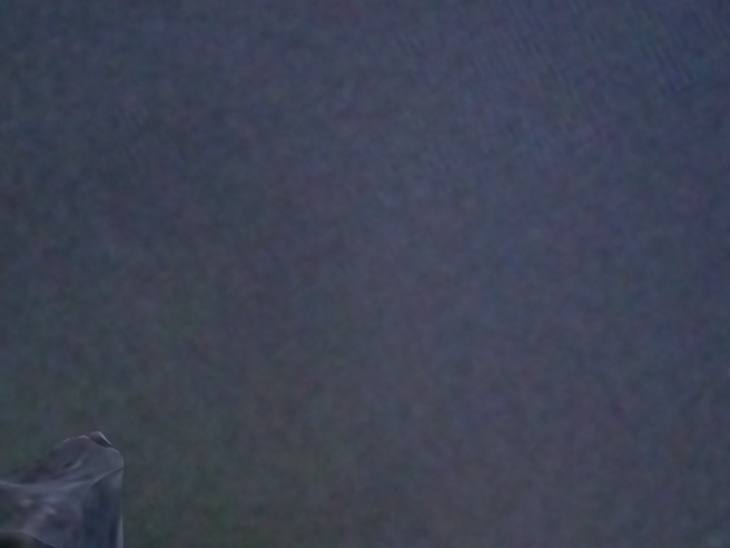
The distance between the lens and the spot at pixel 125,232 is 0.235 metres.
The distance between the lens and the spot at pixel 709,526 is 0.230 metres.
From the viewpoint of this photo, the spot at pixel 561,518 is 0.231 metres away.
